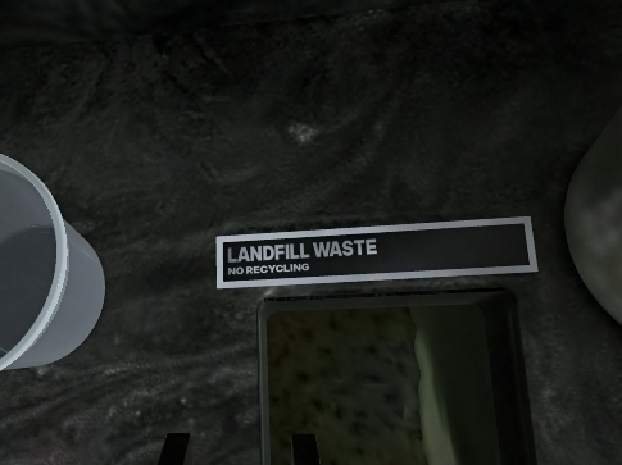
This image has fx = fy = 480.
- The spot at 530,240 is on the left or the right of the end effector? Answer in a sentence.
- For alignment with the spot at 530,240, the direction of travel is right.
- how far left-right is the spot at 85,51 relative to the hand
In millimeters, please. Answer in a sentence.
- Compared with the fingertips, the spot at 85,51 sits off to the side by 113 millimeters left.
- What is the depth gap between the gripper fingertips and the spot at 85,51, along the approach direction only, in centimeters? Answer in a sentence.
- Along the gripper's pointing direction, the spot at 85,51 lies ahead of the fingertips by 23.4 centimeters.
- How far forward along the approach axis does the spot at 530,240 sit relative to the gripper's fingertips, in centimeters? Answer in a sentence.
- The gripper's remaining advance to be level with the spot at 530,240 is 14.2 centimeters.
